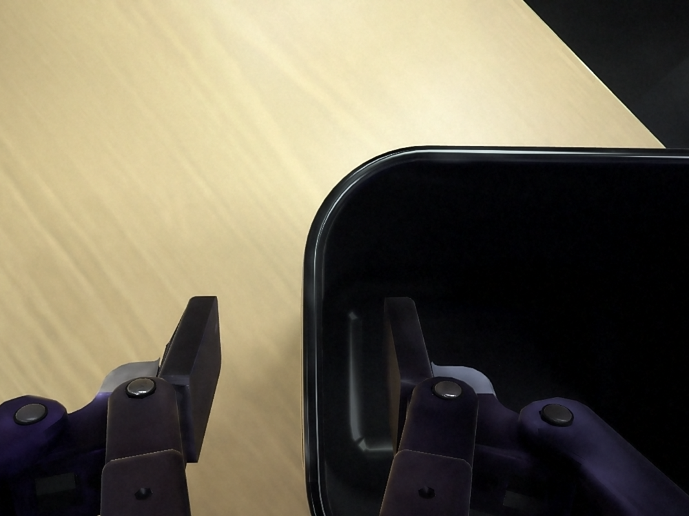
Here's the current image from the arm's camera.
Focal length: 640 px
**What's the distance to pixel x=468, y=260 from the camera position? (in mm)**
about 309 mm

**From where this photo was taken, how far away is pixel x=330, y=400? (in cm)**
about 32.0 cm

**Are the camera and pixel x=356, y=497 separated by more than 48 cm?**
nope

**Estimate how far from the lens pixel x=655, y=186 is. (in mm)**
about 212 mm

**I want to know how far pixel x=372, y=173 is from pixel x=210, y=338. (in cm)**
about 6.8 cm

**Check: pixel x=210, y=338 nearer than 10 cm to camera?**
nope

